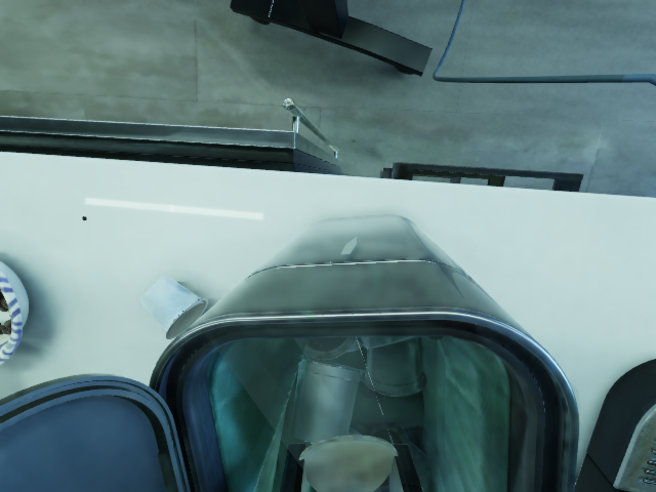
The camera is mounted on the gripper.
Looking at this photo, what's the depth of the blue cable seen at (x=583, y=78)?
38.5 centimetres
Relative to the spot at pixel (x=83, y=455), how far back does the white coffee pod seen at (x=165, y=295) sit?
21.3 centimetres
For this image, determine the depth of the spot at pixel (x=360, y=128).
107.8 centimetres
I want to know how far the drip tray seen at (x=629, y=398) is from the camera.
27.3 centimetres
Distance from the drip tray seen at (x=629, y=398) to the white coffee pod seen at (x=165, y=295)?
43.0 centimetres
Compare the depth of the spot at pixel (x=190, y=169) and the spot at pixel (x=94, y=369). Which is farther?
The spot at pixel (x=94, y=369)
